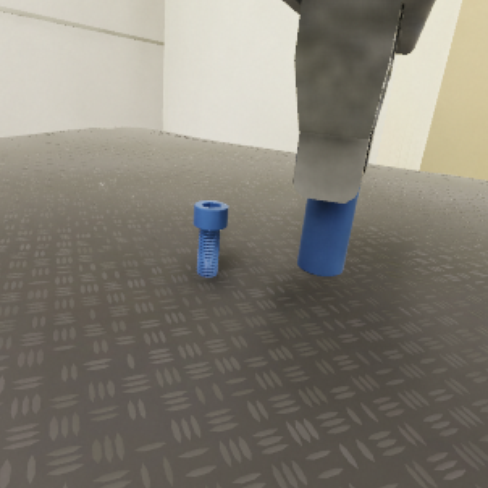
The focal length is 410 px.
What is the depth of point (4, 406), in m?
0.091
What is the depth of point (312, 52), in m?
0.093
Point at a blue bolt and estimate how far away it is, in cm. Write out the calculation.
Pixel: (206, 218)
Edges: (211, 200), (211, 277)
Size in pixels = 277 − 200 = 77 px
Actual size ≈ 2.9 cm
Depth = focal length × actual size / size in pixels = 410 × 2.9 / 77 = 15.4 cm
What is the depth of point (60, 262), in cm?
16.1
